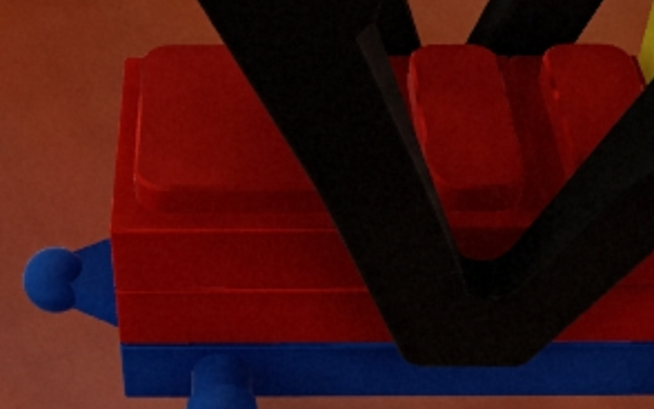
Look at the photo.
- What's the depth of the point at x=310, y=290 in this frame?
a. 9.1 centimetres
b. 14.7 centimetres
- b
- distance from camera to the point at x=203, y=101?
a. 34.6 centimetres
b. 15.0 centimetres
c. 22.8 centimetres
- b
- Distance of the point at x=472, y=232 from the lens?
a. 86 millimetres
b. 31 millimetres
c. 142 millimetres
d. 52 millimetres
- c
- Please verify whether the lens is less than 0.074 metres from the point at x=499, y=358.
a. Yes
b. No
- b
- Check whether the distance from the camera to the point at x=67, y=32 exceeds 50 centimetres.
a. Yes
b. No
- b
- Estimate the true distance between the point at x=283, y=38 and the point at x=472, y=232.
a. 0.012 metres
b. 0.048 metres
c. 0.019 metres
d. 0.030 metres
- b
